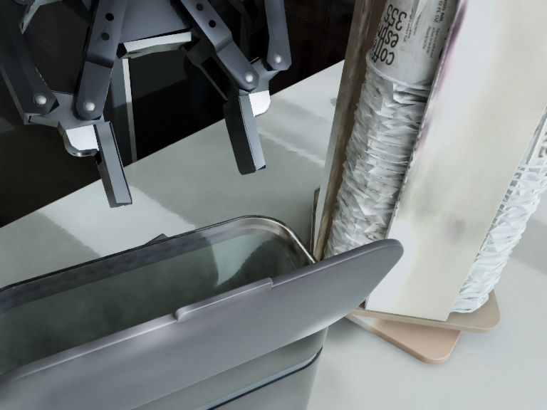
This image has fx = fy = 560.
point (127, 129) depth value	75.4 inches
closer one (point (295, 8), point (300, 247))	point (300, 247)
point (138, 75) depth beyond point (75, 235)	43.5 inches
